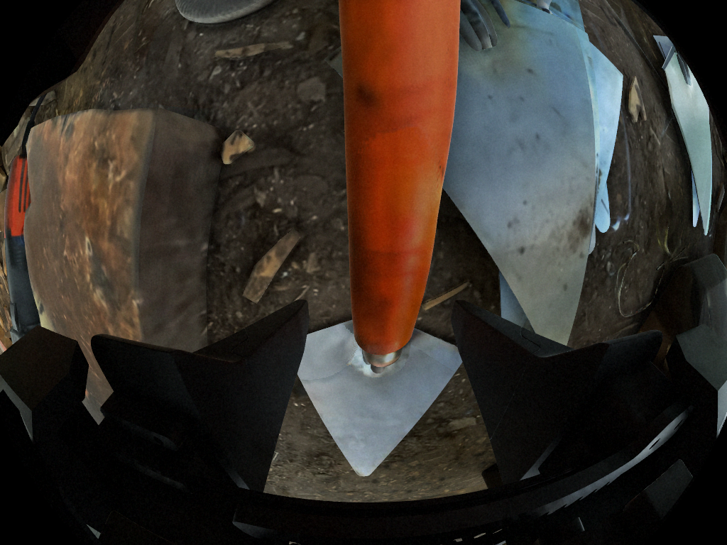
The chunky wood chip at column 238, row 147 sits 13.0 cm from the camera.
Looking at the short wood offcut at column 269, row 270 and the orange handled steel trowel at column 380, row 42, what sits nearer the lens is the orange handled steel trowel.
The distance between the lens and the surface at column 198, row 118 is 12.9 cm.
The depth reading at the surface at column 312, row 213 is 14.7 cm.
